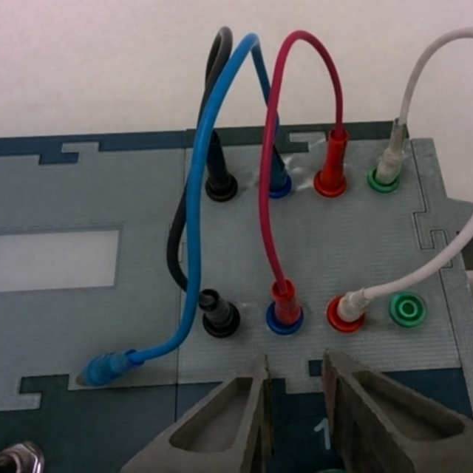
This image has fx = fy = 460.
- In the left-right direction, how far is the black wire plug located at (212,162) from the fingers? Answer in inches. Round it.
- 1in to the left
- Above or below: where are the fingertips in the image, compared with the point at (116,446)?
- above
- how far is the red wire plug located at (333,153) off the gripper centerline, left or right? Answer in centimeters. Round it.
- 2cm to the right
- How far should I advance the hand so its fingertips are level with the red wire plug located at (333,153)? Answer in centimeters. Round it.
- about 5cm
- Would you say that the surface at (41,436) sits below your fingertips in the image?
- yes
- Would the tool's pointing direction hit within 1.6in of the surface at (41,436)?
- no
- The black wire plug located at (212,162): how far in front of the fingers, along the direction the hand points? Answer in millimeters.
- about 54mm
